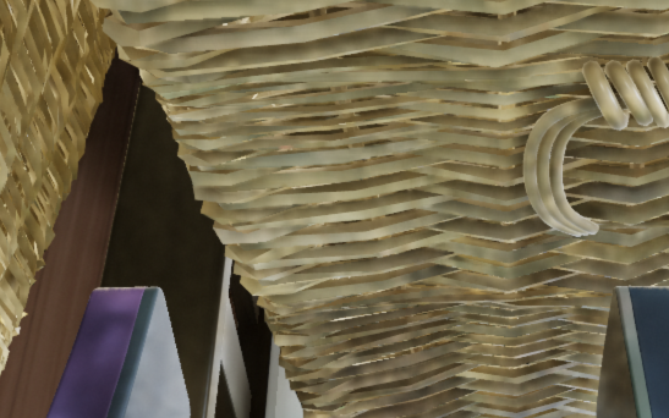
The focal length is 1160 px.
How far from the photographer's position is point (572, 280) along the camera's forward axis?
1.594 ft

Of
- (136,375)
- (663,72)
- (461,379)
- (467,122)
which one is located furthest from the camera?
(461,379)

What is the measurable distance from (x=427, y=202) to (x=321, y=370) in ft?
0.460

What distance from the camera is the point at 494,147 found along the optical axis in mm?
405

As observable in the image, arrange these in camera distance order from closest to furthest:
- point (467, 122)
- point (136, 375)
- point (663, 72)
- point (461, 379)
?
1. point (136, 375)
2. point (663, 72)
3. point (467, 122)
4. point (461, 379)

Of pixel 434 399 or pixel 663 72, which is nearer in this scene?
pixel 663 72

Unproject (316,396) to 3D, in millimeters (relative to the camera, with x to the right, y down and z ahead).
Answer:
(-9, 92, 571)

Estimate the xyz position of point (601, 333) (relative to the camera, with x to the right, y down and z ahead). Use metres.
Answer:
(0.121, 0.056, 0.517)

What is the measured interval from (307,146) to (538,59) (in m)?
0.089

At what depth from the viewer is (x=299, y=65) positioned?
38.0cm

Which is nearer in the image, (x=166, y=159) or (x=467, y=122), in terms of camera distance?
(x=467, y=122)

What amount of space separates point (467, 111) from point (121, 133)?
4.858 feet

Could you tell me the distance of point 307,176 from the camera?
0.429 metres

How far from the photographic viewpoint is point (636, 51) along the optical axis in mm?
357

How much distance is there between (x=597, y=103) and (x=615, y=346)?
0.838 ft

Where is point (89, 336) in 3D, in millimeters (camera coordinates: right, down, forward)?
(-23, 12, 114)

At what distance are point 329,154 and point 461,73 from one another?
6.6 cm

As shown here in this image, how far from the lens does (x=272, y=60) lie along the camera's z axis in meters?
0.372

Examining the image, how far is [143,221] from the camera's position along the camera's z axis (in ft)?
1.873

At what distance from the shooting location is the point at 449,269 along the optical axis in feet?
1.600

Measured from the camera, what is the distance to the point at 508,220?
1.441 ft

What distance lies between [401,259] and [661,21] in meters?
0.172

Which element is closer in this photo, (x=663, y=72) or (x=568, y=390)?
(x=663, y=72)
